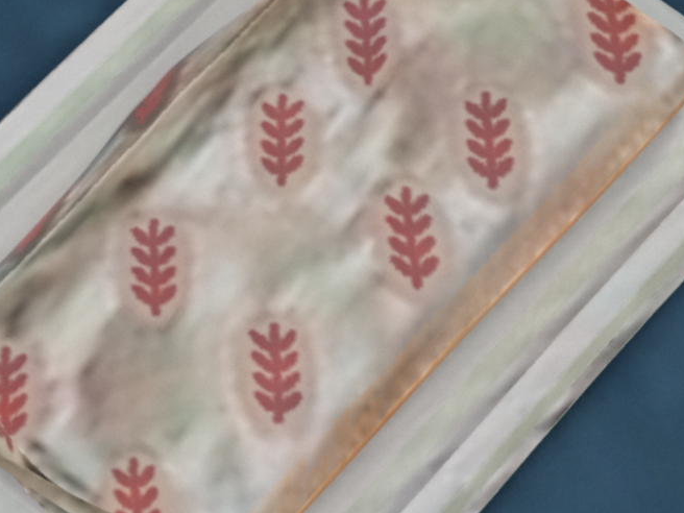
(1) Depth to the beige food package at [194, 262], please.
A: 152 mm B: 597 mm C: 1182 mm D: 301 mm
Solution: B
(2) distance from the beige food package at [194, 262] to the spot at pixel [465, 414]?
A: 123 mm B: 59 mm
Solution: B
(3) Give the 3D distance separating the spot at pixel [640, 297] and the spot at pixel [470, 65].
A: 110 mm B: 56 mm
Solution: B
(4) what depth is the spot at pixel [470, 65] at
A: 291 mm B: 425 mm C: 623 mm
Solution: C
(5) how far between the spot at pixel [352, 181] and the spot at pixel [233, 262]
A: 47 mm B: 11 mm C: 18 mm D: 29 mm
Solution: D
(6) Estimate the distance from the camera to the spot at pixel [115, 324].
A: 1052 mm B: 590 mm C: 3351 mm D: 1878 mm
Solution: B
